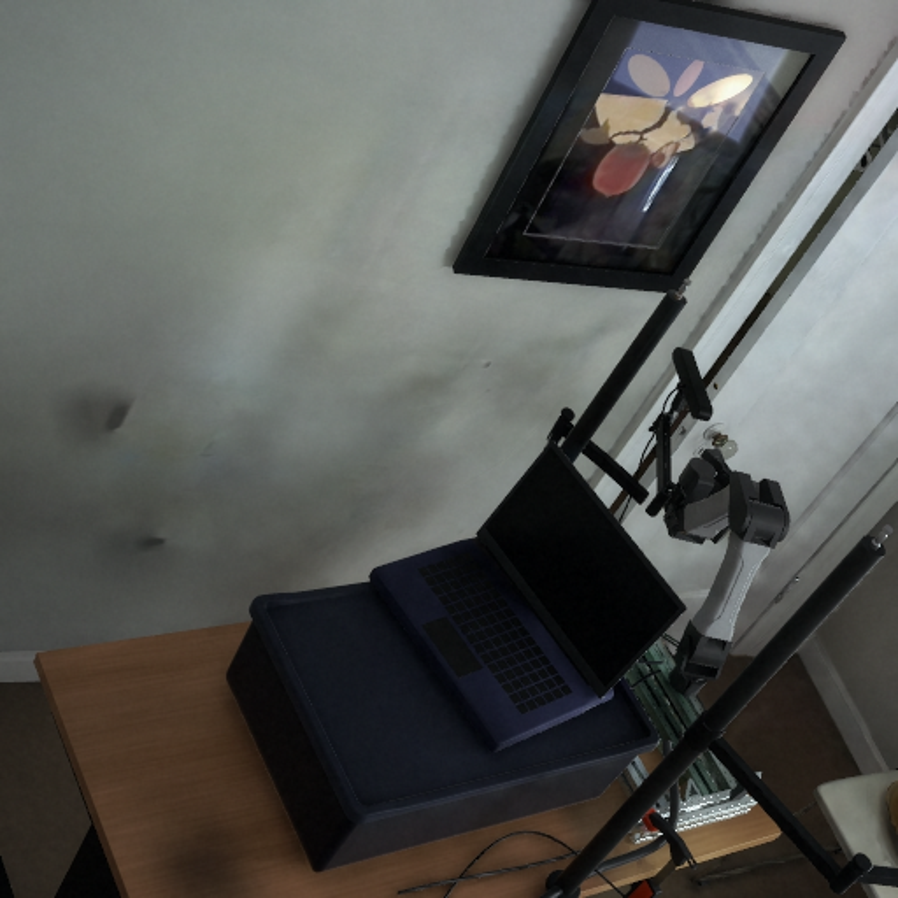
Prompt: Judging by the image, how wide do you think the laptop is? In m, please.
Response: about 0.37 m

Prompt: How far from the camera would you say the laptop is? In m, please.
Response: about 2.67 m

